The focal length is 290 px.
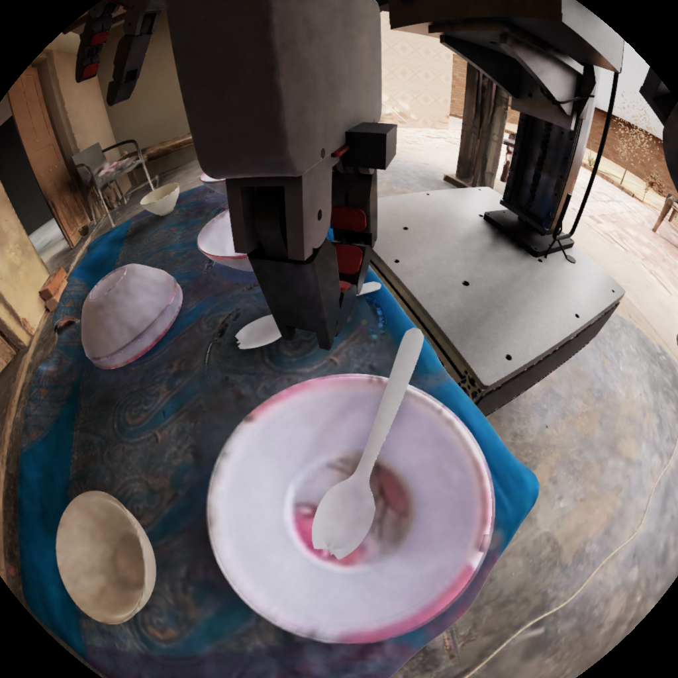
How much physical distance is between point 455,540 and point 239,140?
218mm

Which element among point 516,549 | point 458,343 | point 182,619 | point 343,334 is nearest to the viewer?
point 182,619

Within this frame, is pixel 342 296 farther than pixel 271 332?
No

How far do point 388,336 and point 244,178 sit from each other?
182mm

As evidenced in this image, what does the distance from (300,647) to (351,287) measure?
10.96 inches

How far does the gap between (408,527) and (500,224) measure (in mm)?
609

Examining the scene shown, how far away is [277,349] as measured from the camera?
260 mm

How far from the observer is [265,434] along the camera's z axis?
17.1 cm

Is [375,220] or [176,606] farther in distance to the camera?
[375,220]

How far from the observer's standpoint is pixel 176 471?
187 mm

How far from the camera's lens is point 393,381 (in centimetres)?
16.9

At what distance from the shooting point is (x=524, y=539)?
46.2 cm

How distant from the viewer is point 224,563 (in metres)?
0.108

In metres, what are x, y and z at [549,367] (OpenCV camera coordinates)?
(0.390, 0.052, 0.426)

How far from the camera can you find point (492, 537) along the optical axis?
13.8 cm

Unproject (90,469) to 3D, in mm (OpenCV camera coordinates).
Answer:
(-239, 125, 179)

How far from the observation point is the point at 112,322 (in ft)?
0.785

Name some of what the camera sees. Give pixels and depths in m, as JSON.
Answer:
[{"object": "cream container", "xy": [116, 566], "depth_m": 0.122}, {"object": "white spork", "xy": [271, 332], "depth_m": 0.272}]
